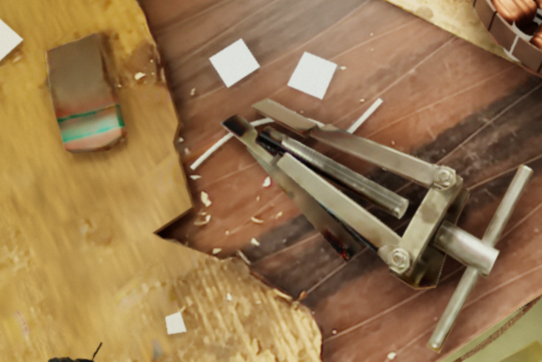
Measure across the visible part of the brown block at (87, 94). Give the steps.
Actual span ≈ 3.2 cm
Edges: (52, 104), (115, 88)
Apparent span = √((115 - 52)² + (104 - 88)²) = 65 px
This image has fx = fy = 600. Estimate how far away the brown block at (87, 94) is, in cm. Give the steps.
Distance from the camera = focal length · actual span / apparent span = 600 · 3.2 / 65 = 29.5 cm
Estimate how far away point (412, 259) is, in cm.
25.4
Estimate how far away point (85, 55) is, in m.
0.310
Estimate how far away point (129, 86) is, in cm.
31.2
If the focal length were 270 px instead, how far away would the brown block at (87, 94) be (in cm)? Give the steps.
Distance from the camera = focal length · actual span / apparent span = 270 · 3.2 / 65 = 13.3 cm
